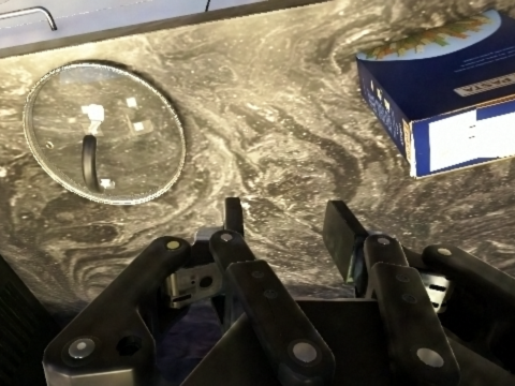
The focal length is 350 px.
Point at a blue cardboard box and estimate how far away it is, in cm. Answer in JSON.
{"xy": [459, 83], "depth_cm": 23.2}
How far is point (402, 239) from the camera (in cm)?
45.9
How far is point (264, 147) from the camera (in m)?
0.379
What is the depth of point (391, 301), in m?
0.089
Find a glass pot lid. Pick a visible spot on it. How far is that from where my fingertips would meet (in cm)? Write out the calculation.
Where the fingertips would meet: at (280, 214), depth ≈ 17.3 cm
Glass pot lid: at (104, 140), depth ≈ 34.8 cm
Ahead = object depth - fingertip depth = 34.8 - 17.3 = 17.5 cm
Right of the fingertips ≈ -14.2 cm
Down from the fingertips ≈ -6.2 cm
Total distance = √(ahead² + right² + down²) = √(17.5² + (-14.2)² + (-6.2)²) = 23.4 cm
